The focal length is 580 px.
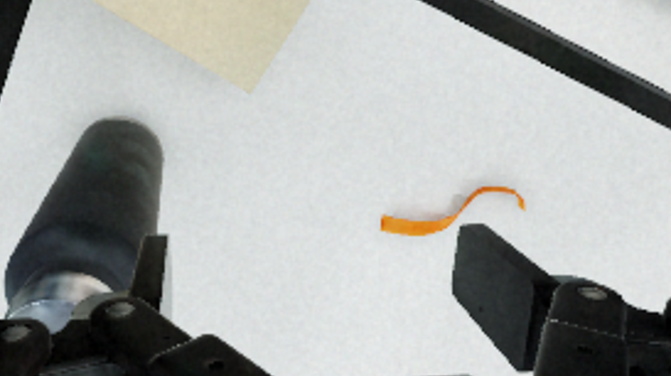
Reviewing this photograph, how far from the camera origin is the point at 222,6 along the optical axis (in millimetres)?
387

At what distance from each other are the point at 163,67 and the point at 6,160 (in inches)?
5.97

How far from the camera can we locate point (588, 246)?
2.013ft

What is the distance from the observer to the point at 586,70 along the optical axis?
140.3 cm

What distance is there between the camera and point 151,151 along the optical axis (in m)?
0.410

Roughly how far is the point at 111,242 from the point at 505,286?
18.3cm

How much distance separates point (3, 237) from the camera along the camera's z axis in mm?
459

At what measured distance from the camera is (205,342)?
9.0cm

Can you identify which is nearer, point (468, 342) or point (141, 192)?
point (141, 192)

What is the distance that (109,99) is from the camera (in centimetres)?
44.3

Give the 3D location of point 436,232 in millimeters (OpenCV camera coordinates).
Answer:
(85, 41, 559)

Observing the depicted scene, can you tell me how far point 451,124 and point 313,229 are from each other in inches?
5.87

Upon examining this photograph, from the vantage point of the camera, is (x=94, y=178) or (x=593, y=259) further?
(x=593, y=259)

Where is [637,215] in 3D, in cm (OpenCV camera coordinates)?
(27.3, 2.6, 61.3)

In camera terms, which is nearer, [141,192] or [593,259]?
[141,192]

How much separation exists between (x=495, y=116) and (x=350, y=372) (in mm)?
282

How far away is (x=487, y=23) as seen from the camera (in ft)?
4.280
